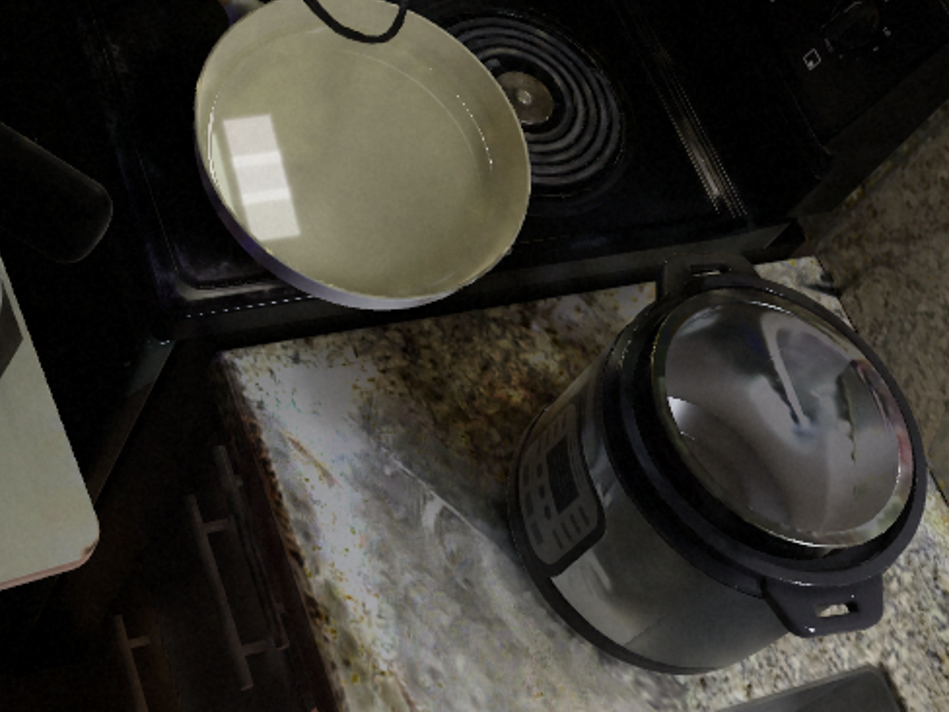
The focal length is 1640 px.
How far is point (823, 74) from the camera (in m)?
1.370
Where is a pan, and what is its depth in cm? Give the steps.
Pixel: (374, 166)
Edge pixels: (194, 106), (528, 202)
Apparent span = sqrt((528 - 194)^2 + (202 - 106)^2) = 348 px
Physical span: about 28.6 cm
Distance from the camera = focal length * physical span / apparent span = 1640 * 28.6 / 348 = 134.8 cm
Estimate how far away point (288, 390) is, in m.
1.310
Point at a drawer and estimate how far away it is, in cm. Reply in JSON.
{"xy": [129, 650], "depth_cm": 166.6}
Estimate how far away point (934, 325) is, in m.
1.452
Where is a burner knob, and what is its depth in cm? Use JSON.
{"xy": [843, 28], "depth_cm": 133.8}
